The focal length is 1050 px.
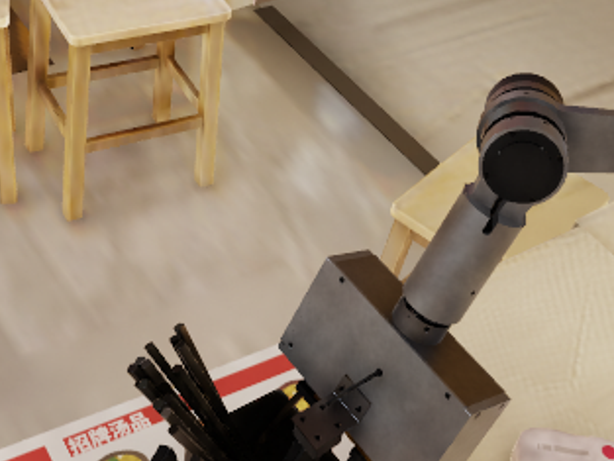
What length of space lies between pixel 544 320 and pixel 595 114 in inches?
20.14

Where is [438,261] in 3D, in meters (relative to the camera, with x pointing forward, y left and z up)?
(0.628, -0.079, -0.019)

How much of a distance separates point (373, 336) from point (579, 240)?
1.943 ft

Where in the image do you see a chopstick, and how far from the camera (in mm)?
(218,405), 761 mm

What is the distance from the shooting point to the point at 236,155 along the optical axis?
2.343 m

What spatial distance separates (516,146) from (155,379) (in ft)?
0.966

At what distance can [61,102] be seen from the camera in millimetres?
2376

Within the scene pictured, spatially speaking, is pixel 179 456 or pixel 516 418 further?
pixel 516 418

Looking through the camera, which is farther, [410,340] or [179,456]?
[179,456]

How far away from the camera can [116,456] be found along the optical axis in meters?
0.902

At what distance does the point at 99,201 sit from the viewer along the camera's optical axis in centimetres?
217.4

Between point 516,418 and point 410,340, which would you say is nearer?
point 410,340

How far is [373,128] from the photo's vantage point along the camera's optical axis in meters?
2.493

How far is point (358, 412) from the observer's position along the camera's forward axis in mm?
682

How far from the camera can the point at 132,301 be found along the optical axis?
6.562ft

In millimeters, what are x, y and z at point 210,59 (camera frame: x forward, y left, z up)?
(2025, 185, 330)

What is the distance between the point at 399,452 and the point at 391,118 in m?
1.913

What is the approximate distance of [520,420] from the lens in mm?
997
